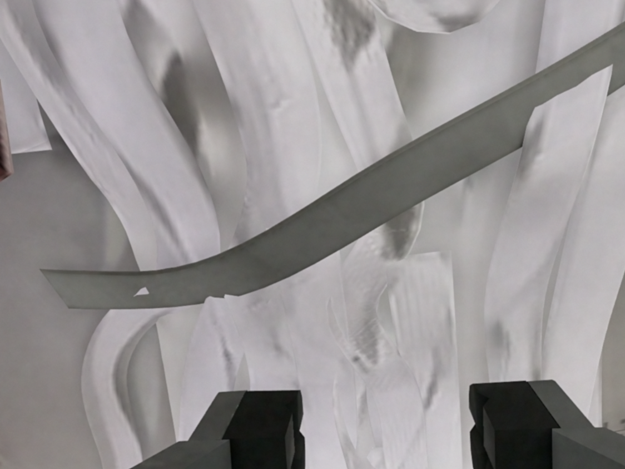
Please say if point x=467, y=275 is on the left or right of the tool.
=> To line up with point x=467, y=275, the gripper must shift right.
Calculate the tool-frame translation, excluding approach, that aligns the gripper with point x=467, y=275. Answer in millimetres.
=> To center point x=467, y=275 on the tool axis, the gripper moves 16 mm right and 26 mm up.
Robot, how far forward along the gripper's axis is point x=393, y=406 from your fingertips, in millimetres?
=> For the fingertips to be even with point x=393, y=406, the arm must advance 13 mm.
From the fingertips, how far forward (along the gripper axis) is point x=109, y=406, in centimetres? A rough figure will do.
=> To be level with point x=109, y=406, the gripper must still advance 3 cm.
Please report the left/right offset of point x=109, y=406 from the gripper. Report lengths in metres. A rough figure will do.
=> The TCP must translate sideways to align with point x=109, y=406, by 0.07 m left.
